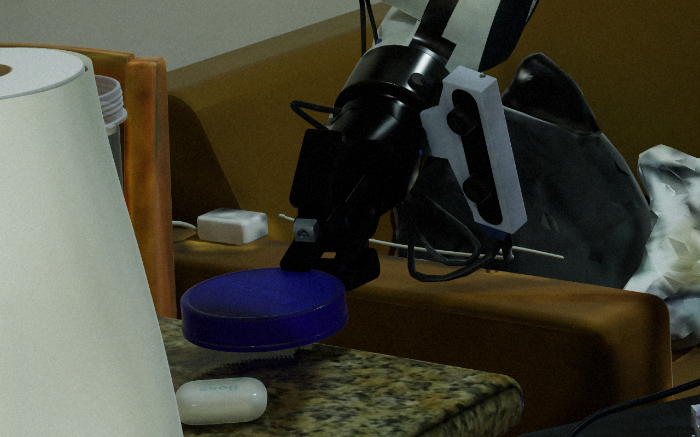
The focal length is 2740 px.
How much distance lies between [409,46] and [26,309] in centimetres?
66.2

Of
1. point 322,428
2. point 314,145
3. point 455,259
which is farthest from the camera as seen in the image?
point 455,259

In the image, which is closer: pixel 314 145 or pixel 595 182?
pixel 314 145

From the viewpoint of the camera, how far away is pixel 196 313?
72.37 inches

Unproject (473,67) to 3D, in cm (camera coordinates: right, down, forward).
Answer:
(9.3, -11.4, 206.1)

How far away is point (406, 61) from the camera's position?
203.4 cm

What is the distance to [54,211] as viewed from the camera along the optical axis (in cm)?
144.3

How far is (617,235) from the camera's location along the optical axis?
3.45m

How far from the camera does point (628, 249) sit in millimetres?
3462

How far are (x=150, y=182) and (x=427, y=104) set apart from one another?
21.71 inches

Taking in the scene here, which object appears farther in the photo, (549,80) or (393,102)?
(549,80)

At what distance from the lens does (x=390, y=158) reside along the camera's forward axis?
1.98 metres

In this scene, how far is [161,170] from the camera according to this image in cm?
252.3

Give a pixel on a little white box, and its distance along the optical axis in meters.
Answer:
(209, 405), 1.740 meters

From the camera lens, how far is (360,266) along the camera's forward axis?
2.00m

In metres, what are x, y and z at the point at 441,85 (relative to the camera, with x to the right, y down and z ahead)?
(0.068, -0.099, 2.036)

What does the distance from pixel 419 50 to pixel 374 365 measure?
1.001 ft

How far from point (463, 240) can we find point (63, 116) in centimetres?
193.3
